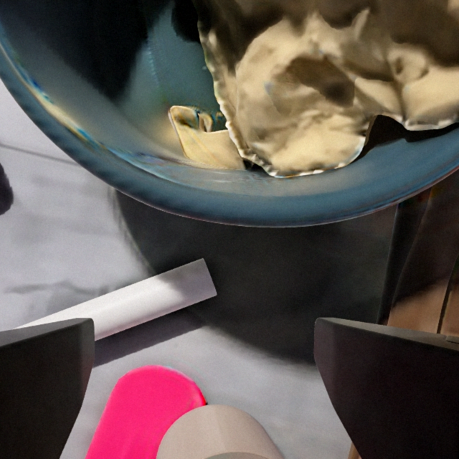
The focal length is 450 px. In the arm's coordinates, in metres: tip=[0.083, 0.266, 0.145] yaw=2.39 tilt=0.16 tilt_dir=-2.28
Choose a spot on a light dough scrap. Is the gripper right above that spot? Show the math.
Light dough scrap: pixel (223, 153)
Going straight down, the gripper lands at: (195, 301)
Error right in the image ≈ 0.015 m
Error up in the image ≈ 0.075 m
Image right, in the arm's axes = (cos(yaw), sin(yaw)) = (cos(2.39), sin(2.39)) = (-0.731, 0.683)
Image up, in the arm's axes = (-sin(yaw), cos(yaw)) = (-0.683, -0.731)
Move = error right · image right + error up · image up = 0.015 · (-0.731, 0.683) + 0.075 · (-0.683, -0.731) = (-0.062, -0.045) m
New position = tip + move = (0.083, 0.266) + (-0.062, -0.045) = (0.021, 0.221) m
Distance to move = √((-0.062)² + (-0.045)²) = 0.077 m
Lined up (within 0.02 m)? 0.077 ≥ 0.02, so no
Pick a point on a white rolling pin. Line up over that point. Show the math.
White rolling pin: pixel (113, 307)
Going straight down, the gripper lands at: (195, 301)
Error right in the image ≈ -0.040 m
Error up in the image ≈ -0.001 m
Image right, in the arm's axes = (cos(yaw), sin(yaw)) = (cos(2.39), sin(2.39)) = (-0.731, 0.683)
Image up, in the arm's axes = (-sin(yaw), cos(yaw)) = (-0.683, -0.731)
Move = error right · image right + error up · image up = -0.040 · (-0.731, 0.683) + (-0.001) · (-0.683, -0.731) = (0.030, -0.027) m
New position = tip + move = (0.083, 0.266) + (0.030, -0.027) = (0.113, 0.239) m
Distance to move = √(0.030² + (-0.027)²) = 0.040 m
Already lined up (within 0.02 m)? 0.040 ≥ 0.02, so no
